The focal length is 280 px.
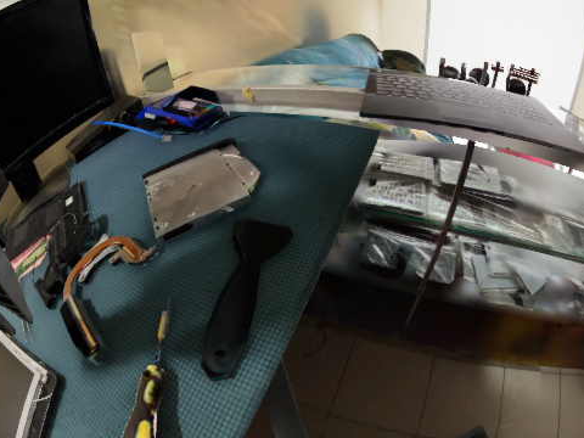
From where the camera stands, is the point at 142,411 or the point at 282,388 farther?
the point at 282,388

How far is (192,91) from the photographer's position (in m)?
0.44

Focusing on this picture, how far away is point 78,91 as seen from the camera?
36.8 centimetres

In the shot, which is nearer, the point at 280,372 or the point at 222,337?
the point at 222,337

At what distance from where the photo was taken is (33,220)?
11.77 inches

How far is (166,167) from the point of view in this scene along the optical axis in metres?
0.33

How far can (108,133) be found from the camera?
467 mm

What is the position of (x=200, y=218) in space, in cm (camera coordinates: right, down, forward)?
(-8.8, -0.1, 25.4)

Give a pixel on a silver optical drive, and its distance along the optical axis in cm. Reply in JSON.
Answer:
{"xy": [200, 181], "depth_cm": 29.8}

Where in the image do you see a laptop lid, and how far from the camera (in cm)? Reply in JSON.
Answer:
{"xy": [50, 386], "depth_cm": 13.8}

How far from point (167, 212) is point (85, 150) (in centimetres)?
36.6

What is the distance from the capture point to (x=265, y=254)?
0.23m

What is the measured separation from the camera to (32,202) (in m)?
0.34

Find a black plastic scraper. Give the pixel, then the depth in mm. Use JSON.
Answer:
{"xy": [258, 235], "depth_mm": 242}

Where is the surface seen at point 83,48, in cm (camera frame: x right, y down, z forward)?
(-39.2, -31.0, 33.9)

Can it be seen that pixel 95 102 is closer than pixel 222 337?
No

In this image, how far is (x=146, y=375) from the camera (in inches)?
5.68

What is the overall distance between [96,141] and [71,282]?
37.3cm

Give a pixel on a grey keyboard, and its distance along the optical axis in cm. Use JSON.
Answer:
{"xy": [428, 97], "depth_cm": 32.1}

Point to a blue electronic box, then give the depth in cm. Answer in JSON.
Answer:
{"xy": [185, 118], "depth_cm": 39.2}

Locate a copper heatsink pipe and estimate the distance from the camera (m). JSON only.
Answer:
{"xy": [89, 262], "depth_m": 0.234}

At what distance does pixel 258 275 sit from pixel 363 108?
0.22 meters

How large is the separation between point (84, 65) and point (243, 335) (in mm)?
538
